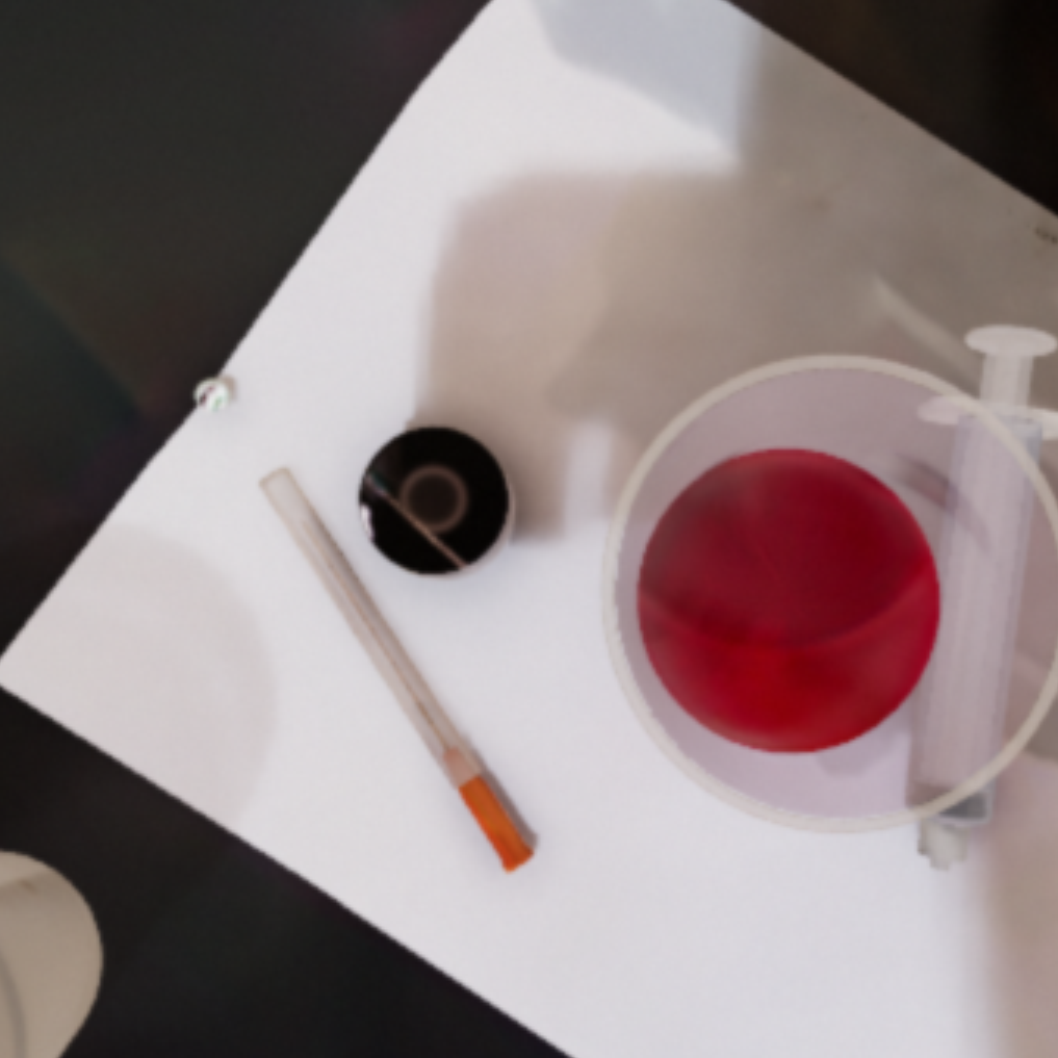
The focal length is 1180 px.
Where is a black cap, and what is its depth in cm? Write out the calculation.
Position in the image: (447, 500)
Edge pixels: (380, 448), (492, 560)
Size in pixels = √((492 - 380)² + (560 - 448)²) = 158 px
True size ≈ 3.2 cm
Depth = focal length · true size / size in pixels = 1180 · 3.2 / 158 = 23.9 cm
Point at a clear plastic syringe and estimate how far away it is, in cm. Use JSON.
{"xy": [1012, 372], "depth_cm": 25.2}
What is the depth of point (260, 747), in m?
0.252
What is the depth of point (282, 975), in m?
0.250
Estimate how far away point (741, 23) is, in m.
0.267
